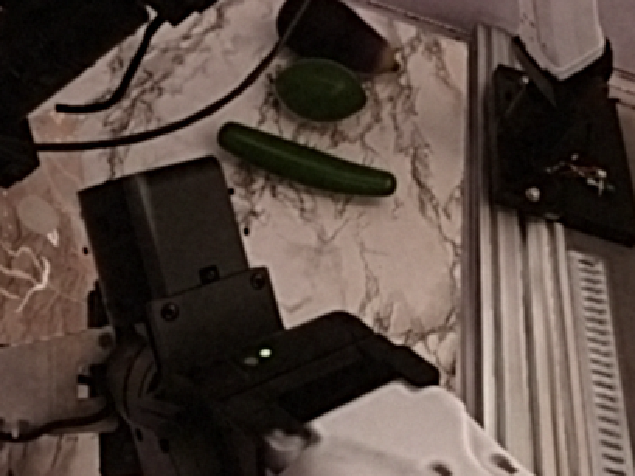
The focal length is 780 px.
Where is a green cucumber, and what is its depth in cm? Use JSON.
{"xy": [249, 143], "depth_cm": 69.2}
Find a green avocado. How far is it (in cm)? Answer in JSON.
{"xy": [317, 93], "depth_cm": 73.8}
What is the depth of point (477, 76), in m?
0.916
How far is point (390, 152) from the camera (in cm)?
78.3
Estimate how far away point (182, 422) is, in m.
0.244
